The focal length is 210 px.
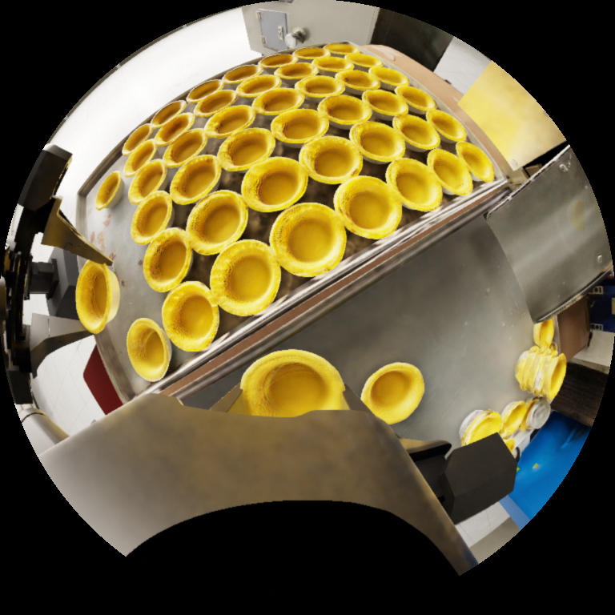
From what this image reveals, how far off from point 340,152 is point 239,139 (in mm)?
111

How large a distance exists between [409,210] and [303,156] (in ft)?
0.384

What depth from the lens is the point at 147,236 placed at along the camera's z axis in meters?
0.181

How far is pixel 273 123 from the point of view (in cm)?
16.6

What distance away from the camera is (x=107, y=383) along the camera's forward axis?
29.5cm

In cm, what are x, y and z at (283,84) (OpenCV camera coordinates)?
(-3.5, -32.7, 18.7)

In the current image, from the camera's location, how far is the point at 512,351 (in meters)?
0.196

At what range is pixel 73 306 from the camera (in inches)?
9.98

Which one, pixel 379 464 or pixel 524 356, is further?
pixel 524 356

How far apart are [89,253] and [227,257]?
12.1 cm

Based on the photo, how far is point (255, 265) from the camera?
0.183m

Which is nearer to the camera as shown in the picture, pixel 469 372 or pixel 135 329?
pixel 135 329

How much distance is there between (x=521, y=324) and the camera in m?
0.195

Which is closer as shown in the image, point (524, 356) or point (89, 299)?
point (89, 299)

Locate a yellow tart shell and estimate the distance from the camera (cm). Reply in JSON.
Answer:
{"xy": [149, 182], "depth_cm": 18.7}

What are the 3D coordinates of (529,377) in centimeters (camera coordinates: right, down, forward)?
(30.5, 9.6, 16.5)

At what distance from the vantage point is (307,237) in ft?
0.596

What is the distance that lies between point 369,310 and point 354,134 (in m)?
0.186
